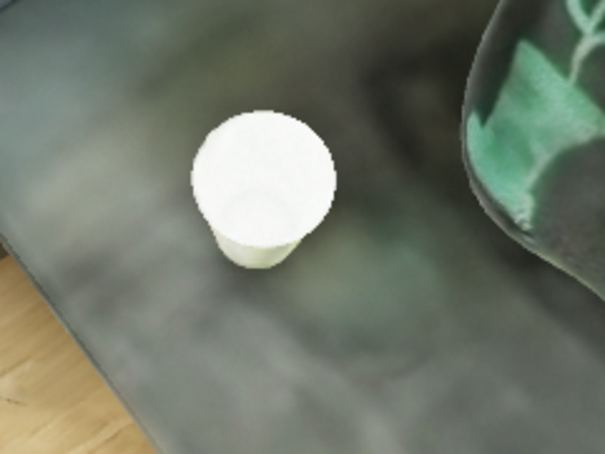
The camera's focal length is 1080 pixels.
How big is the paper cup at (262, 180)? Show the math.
Physical size ≈ 9.1 cm
Edge pixels: (213, 230), (313, 130)
Size in pixels = √((313 − 213)² + (230 − 130)²) = 141 px
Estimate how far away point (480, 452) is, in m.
0.734
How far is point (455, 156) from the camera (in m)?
0.801
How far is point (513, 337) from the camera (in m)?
0.758
